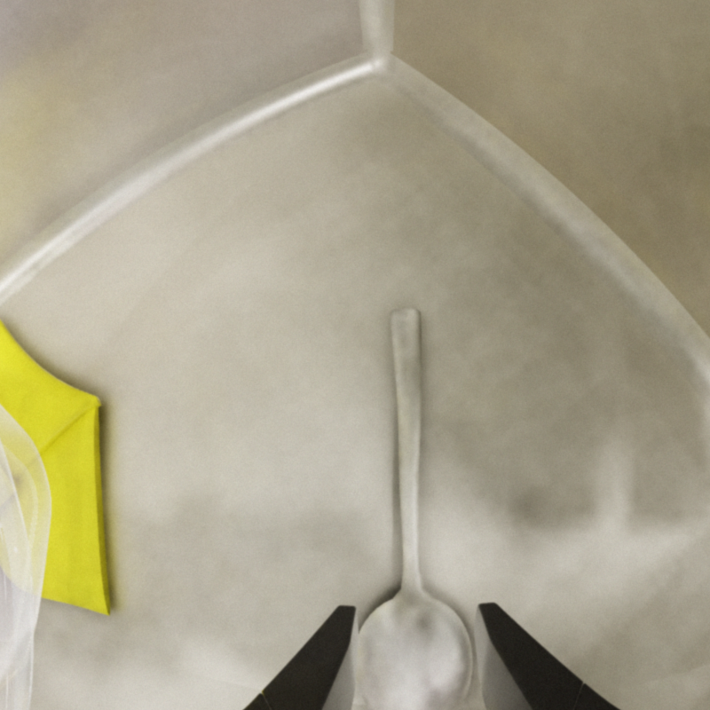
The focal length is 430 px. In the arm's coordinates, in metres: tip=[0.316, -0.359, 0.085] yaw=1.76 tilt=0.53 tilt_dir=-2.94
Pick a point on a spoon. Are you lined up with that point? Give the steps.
Spoon: at (407, 660)
Where the gripper would land: (412, 593)
Offset right in the picture ≈ -0.001 m
Offset up in the picture ≈ -0.022 m
Picture right, in the arm's axes = (cos(yaw), sin(yaw)) = (cos(1.76), sin(1.76)) = (-0.188, 0.982)
Picture up, in the arm's axes = (-sin(yaw), cos(yaw)) = (-0.982, -0.188)
Move = offset right × picture right + offset up × picture up = -0.001 × (-0.188, 0.982) + (-0.022) × (-0.982, -0.188) = (0.022, 0.003) m
New position = tip + move = (0.316, -0.359) + (0.022, 0.003) = (0.338, -0.356) m
Length of the move = √(0.022² + 0.003²) = 0.022 m
Lined up (within 0.02 m)? 0.022 ≥ 0.02, so no
